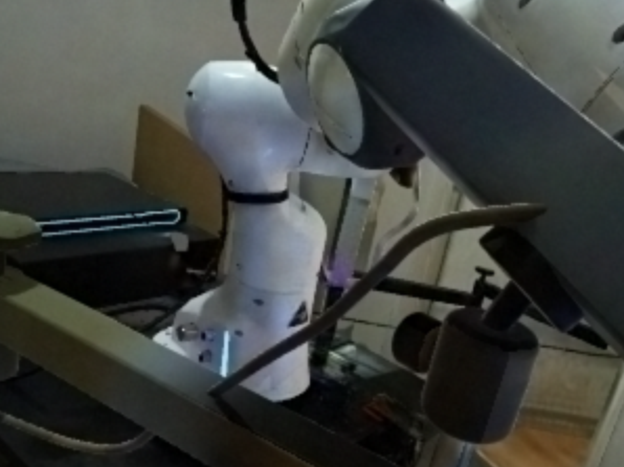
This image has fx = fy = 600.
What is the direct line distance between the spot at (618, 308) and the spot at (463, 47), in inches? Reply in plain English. 3.0 inches
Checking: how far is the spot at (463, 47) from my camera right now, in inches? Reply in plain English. Close to 6.0 inches.
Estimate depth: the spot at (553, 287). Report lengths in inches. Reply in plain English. It's roughly 4.9 inches from the lens.
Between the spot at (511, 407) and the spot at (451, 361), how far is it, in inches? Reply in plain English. Approximately 0.8 inches.
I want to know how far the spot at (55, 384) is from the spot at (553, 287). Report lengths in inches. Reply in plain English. About 29.7 inches.
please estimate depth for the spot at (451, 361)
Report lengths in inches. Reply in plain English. About 5.9 inches.
